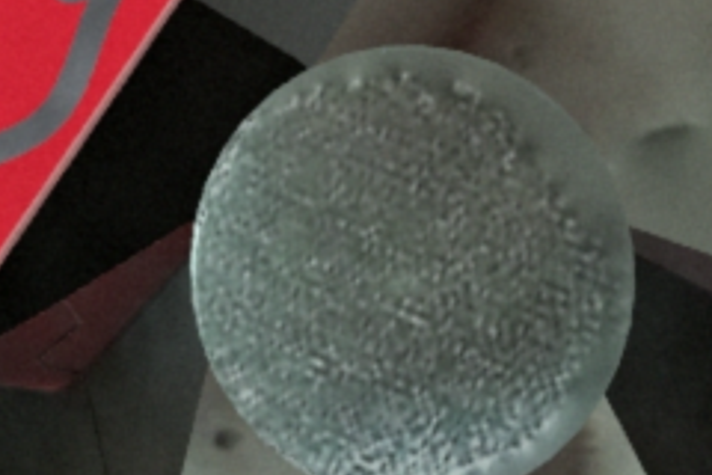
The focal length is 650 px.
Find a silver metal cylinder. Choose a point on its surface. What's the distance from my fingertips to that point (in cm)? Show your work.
Where the fingertips would meet: pixel (374, 245), depth ≈ 11.2 cm
Silver metal cylinder: pixel (419, 369), depth ≈ 7.8 cm
Forward = object depth - fingertip depth = 7.8 - 11.2 = -3.4 cm
Right of the fingertips ≈ 0.3 cm
Down from the fingertips ≈ 1.3 cm
Distance = √(forward² + right² + down²) = √((-3.4)² + 0.3² + 1.3²) = 3.7 cm
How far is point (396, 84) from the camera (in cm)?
8.0
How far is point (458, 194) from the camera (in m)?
0.08
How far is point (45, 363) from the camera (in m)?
0.06
